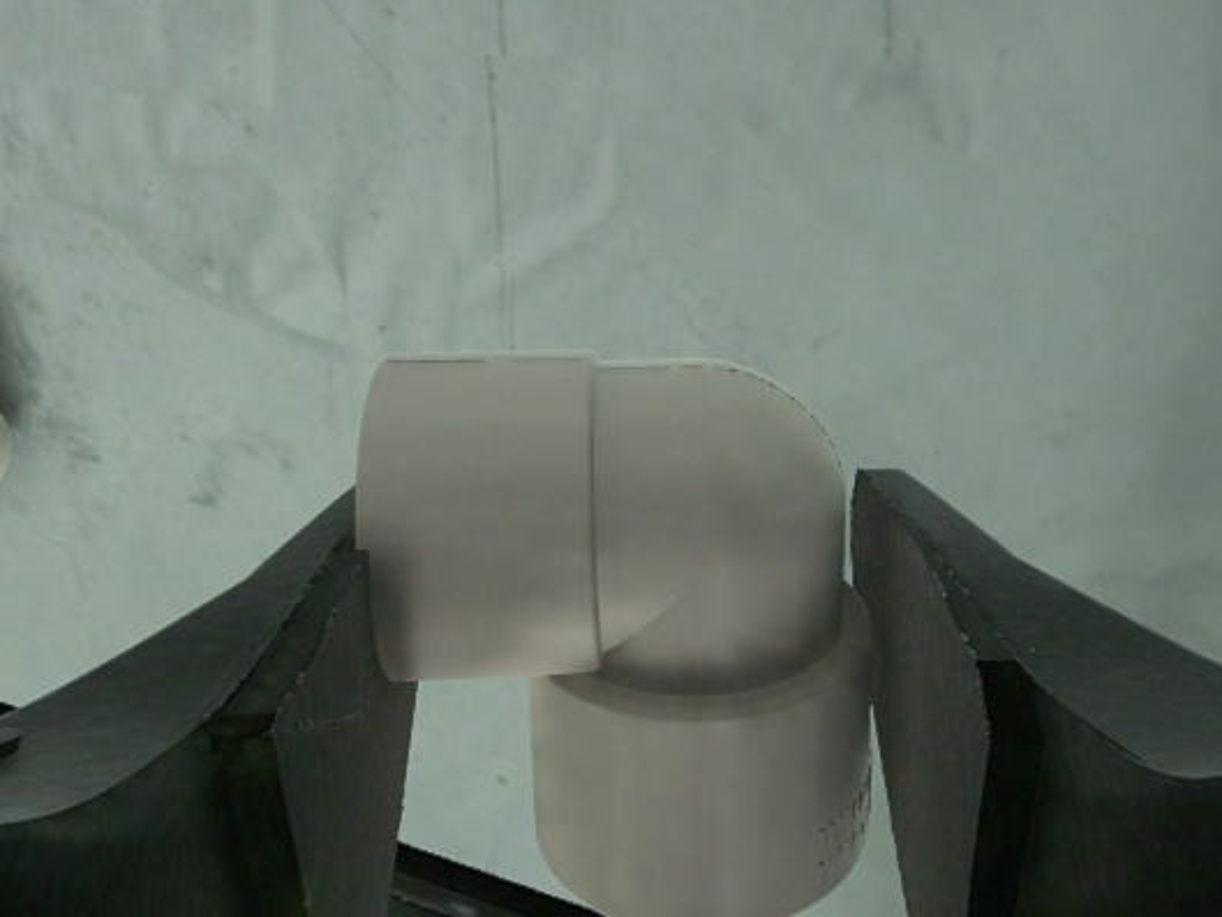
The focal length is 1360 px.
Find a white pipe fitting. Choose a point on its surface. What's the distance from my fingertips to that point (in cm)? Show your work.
Where the fingertips would meet: pixel (633, 460), depth ≈ 14.5 cm
White pipe fitting: pixel (728, 507), depth ≈ 12.3 cm
Ahead = object depth - fingertip depth = 12.3 - 14.5 = -2.2 cm
Right of the fingertips ≈ 1.0 cm
Down from the fingertips ≈ 0.3 cm
Straight-line distance = √(ahead² + right² + down²) = √((-2.2)² + 1.0² + 0.3²) = 2.4 cm
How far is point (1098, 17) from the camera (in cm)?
20.5
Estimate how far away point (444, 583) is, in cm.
12.1
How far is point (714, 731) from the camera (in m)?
0.125
